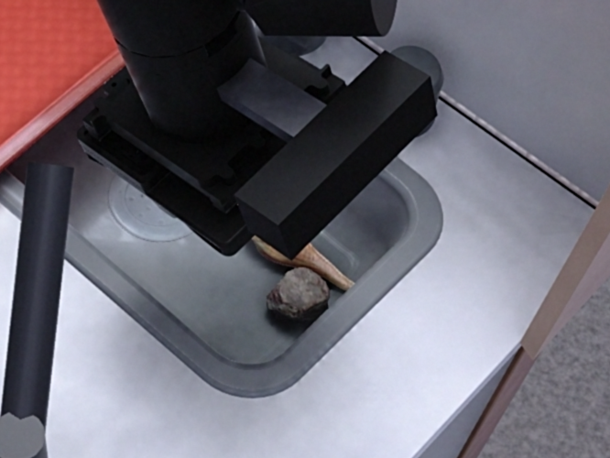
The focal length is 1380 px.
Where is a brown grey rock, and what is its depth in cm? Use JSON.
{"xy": [307, 288], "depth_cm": 79.4}
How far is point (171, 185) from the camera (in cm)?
62.1
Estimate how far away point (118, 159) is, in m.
0.629
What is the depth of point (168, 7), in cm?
53.1
